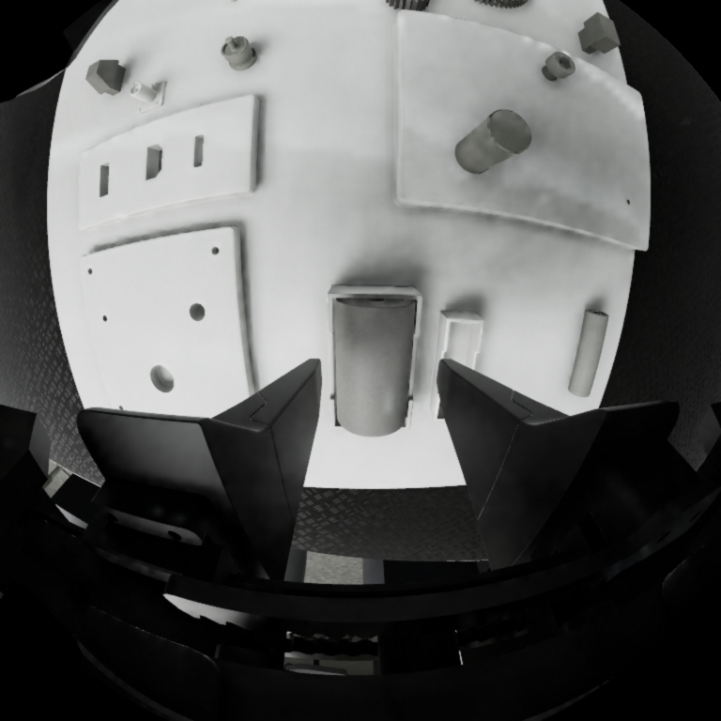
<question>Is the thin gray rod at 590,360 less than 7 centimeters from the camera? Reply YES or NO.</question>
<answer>NO</answer>
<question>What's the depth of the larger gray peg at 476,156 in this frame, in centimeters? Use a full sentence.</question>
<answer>The camera is separated from the larger gray peg at 476,156 by 8.8 centimeters.</answer>
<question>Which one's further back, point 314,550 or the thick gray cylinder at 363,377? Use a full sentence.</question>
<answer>Measured from the camera, the farther of point 314,550 and the thick gray cylinder at 363,377 is point 314,550.</answer>
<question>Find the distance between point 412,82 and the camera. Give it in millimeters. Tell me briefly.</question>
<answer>The depth of point 412,82 is 90 millimeters.</answer>
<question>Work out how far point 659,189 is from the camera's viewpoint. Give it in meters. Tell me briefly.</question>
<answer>From the lens, point 659,189 is about 0.112 meters away.</answer>
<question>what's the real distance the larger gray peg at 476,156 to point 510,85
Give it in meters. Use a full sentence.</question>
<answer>Measured in 3D, the distance from the larger gray peg at 476,156 to point 510,85 is 0.057 meters.</answer>
